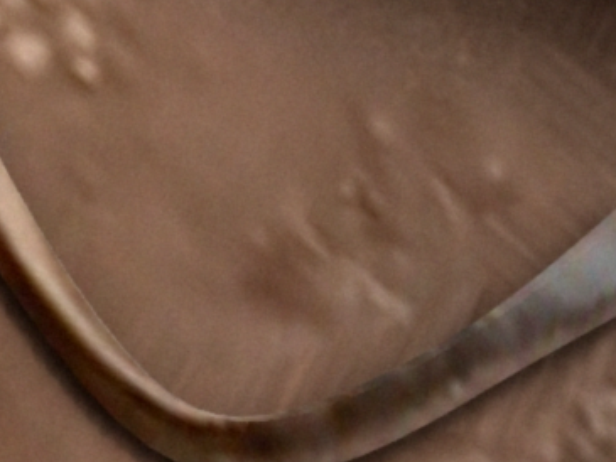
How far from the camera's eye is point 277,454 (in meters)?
0.26

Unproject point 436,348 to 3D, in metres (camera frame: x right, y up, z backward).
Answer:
(0.016, -0.015, -0.289)

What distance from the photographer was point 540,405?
0.984 feet

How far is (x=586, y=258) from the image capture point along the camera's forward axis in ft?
1.02

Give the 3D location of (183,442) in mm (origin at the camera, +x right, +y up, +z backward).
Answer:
(-14, -24, -257)

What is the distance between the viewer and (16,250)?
0.26 m

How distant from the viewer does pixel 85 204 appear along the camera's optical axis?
0.27 m

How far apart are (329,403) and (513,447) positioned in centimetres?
3.2

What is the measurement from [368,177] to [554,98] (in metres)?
0.04

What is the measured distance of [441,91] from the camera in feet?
1.05

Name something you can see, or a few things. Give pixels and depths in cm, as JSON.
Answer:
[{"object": "bent strip", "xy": [554, 302], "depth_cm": 30.3}]

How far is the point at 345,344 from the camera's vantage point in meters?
0.28

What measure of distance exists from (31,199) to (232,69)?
0.04m

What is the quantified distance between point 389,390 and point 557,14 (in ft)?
0.29

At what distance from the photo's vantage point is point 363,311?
289mm
